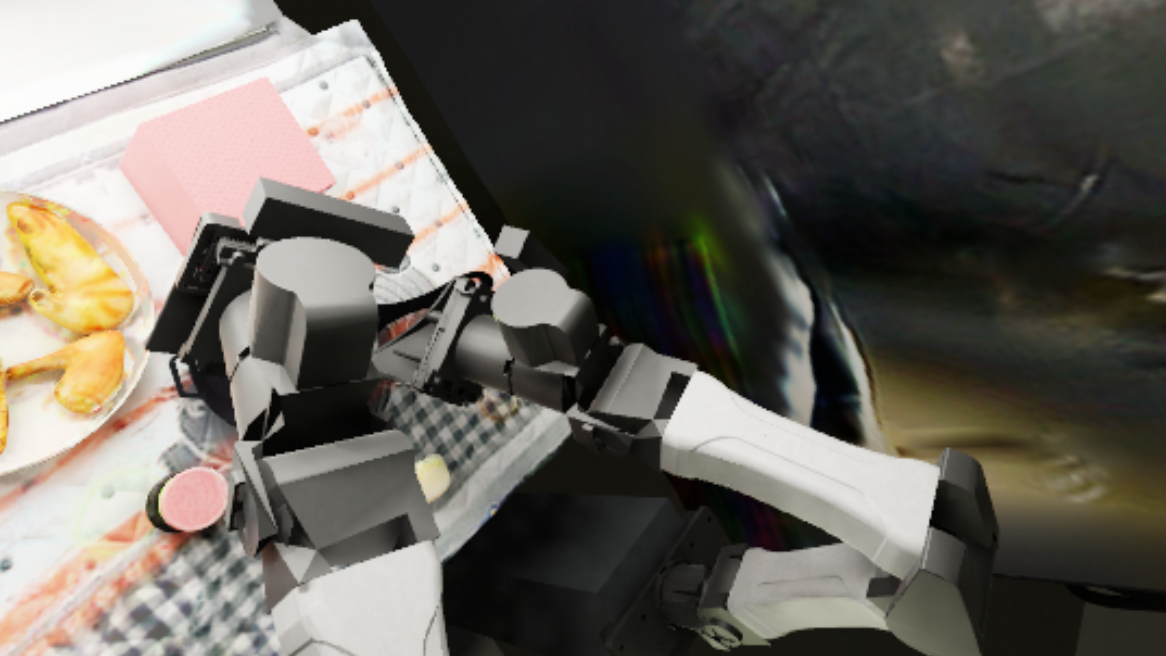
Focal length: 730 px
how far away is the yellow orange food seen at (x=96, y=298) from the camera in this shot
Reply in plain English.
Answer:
Around 527 mm.
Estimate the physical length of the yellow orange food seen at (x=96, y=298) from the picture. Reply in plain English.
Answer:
That's around 96 mm.
